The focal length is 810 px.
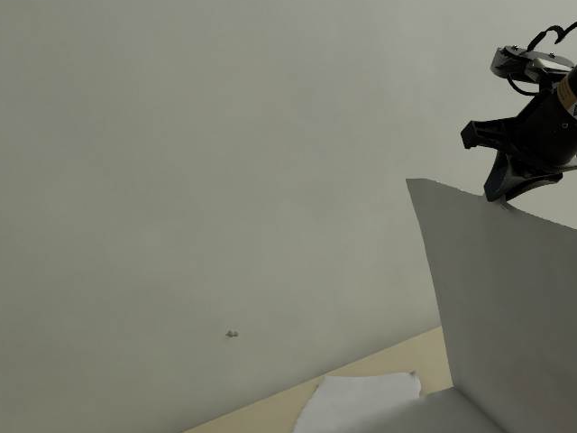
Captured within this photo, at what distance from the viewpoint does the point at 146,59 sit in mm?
1102

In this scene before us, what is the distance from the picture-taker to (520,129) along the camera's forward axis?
782mm

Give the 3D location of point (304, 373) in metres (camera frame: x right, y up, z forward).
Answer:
(0.025, -0.249, 1.293)

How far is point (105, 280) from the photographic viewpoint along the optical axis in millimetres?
1136

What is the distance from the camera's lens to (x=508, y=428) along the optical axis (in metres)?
1.021

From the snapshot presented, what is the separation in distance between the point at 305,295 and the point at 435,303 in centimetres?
24.3

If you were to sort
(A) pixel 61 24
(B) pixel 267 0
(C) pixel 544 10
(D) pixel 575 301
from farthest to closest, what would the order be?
1. (C) pixel 544 10
2. (B) pixel 267 0
3. (A) pixel 61 24
4. (D) pixel 575 301

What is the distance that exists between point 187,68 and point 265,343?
1.426 feet

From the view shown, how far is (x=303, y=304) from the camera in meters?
1.270

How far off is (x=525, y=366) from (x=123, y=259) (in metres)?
0.555

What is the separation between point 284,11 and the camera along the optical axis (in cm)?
117.0

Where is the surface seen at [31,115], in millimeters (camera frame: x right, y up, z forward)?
(-337, 133, 1055)

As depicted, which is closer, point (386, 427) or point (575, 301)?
point (575, 301)

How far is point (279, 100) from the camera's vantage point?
1192 mm

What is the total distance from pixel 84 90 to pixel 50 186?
0.135m

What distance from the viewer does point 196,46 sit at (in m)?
1.127

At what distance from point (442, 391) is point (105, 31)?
676 mm

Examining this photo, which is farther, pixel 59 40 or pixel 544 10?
pixel 544 10

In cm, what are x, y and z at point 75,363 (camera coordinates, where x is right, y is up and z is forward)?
(-30.0, -20.7, 113.9)

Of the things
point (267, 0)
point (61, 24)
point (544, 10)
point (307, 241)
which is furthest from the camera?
point (544, 10)

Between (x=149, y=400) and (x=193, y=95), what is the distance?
449 mm

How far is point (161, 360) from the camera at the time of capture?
119.1 centimetres
